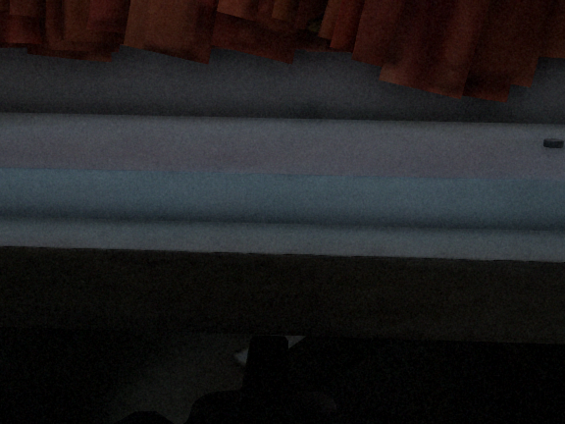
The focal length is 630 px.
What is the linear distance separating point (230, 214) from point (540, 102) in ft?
0.495

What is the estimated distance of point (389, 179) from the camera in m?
0.156

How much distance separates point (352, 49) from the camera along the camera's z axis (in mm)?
211

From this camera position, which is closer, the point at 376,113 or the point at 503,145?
the point at 503,145

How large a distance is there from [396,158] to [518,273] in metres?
0.054

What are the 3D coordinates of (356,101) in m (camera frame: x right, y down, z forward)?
(0.030, -0.044, 0.251)

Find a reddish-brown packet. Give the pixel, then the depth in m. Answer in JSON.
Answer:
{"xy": [373, 16], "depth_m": 0.203}

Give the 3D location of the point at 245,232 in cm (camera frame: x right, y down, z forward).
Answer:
(-0.9, 0.5, 15.4)

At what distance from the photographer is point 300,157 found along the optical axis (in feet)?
0.583

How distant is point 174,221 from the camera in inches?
6.37

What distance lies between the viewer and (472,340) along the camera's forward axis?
0.463ft

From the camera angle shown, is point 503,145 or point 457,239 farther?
point 503,145

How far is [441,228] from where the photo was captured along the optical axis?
0.158 m

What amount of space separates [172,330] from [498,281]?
0.243 ft

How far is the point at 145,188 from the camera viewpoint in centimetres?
16.0

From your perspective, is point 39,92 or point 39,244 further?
point 39,92

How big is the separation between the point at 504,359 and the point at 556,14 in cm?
67.3

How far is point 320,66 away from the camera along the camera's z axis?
24.8 cm
